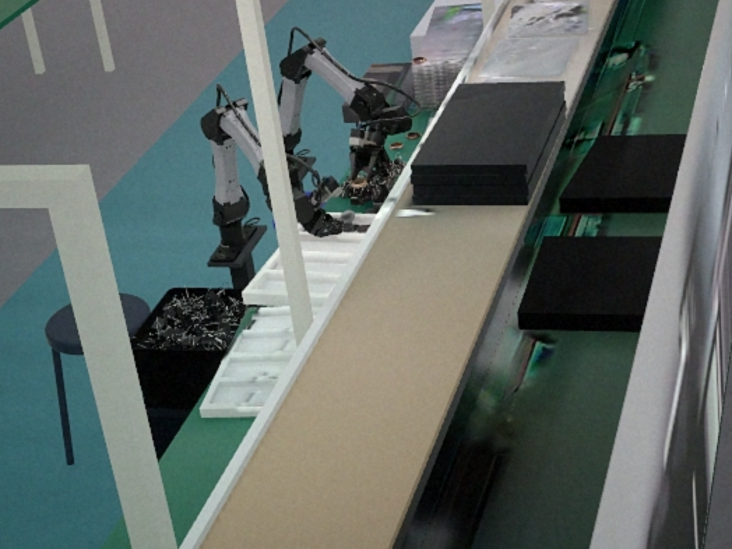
How far does the camera sit from the spot at column 330, row 78?
a. 25.78 m
b. 14.23 m
c. 4.33 m
d. 7.85 m
c. 4.33 m
Tell me how far it is between the spot at column 204, row 310 and the stool seen at column 59, row 328.
a. 1.36 m
b. 0.78 m
b. 0.78 m
camera to the stool seen at column 59, row 328 distance pls
a. 9.05 m
b. 17.50 m
c. 4.68 m
c. 4.68 m
How far is the spot at column 569, row 315 from me, looking through this camera?
a. 3.62 m
b. 1.68 m
a. 3.62 m
Check: the spot at column 503, row 101 nearer than 2.8 m to camera?
a. No
b. Yes
a. No
Find the depth of the spot at column 196, row 335.
a. 4.02 m
b. 8.76 m
a. 4.02 m
